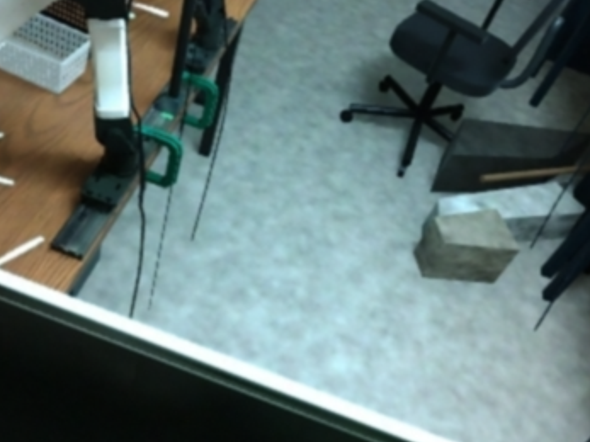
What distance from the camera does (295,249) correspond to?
7.477 feet

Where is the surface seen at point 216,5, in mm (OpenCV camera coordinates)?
(-183, -502, 1496)

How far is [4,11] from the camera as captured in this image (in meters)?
0.921

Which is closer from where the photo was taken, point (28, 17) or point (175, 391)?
point (175, 391)

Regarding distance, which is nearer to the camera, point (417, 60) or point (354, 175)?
point (417, 60)

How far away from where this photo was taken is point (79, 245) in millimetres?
1104

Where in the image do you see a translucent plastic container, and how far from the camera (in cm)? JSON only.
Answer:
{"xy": [9, 58], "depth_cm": 134.2}

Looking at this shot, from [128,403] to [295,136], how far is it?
85.74 inches

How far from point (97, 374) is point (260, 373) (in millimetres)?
152

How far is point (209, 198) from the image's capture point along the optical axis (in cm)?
233.0

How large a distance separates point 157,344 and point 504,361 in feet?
6.240

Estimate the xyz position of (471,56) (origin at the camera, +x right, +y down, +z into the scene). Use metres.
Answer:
(0.689, -0.642, 2.556)

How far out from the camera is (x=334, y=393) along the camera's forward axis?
194.0 centimetres

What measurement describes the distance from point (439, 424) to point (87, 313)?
1658mm

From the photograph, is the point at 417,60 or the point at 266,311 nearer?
the point at 266,311

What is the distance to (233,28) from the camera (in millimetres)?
1712

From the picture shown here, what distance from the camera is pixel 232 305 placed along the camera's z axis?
2.047 meters

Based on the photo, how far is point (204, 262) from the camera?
2.129 m
